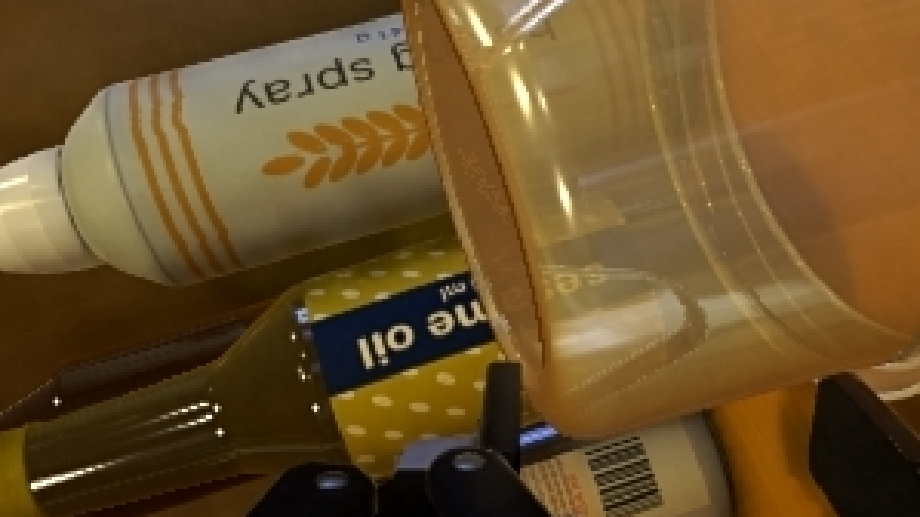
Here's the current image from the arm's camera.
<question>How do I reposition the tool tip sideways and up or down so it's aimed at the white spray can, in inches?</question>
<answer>Adjust 4.3 inches left and 1.9 inches up.</answer>
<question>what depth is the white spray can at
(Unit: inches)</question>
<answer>Roughly 7.8 inches from the viewpoint.</answer>
